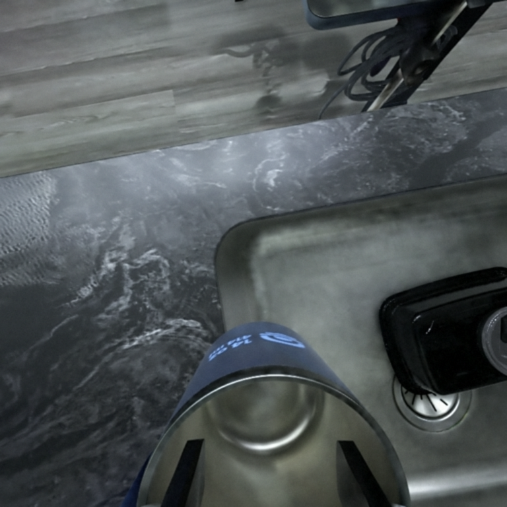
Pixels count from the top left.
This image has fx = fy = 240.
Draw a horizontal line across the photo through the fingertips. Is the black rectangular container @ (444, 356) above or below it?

above

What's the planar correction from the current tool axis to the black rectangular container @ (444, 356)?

0.240m to the right; 0.030m down

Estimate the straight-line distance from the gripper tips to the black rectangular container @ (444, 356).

0.323m

